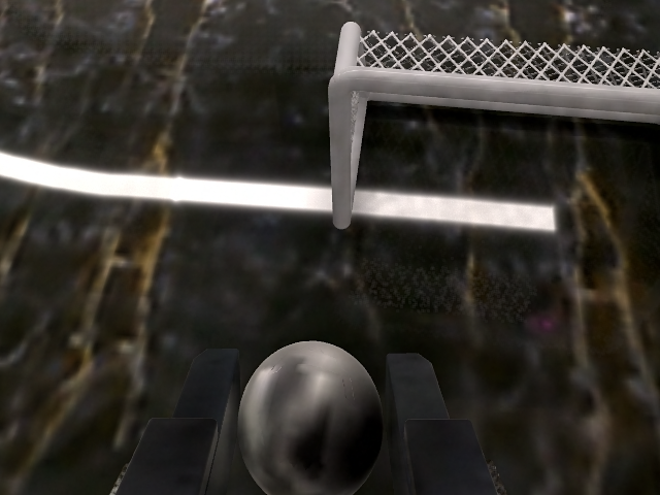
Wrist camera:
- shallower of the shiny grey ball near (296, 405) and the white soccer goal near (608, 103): shiny grey ball
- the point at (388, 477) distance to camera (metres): 0.169
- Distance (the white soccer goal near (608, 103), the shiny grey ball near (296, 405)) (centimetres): 9.6
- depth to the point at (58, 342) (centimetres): 19.1
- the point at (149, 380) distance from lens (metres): 0.185
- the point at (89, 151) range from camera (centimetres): 22.9
